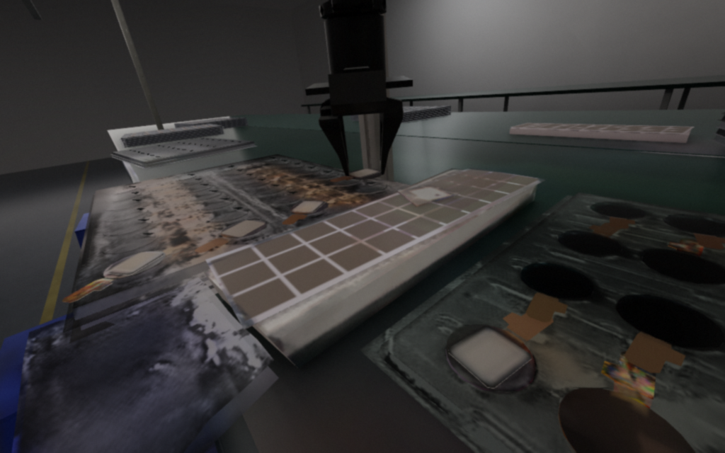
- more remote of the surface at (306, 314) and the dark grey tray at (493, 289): dark grey tray at (493, 289)
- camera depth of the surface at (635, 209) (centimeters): 28.5
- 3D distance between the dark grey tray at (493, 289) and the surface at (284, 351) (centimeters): 13.6
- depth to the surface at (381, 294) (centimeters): 18.9
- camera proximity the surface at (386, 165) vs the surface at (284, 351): surface at (284, 351)
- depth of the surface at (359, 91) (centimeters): 21.6
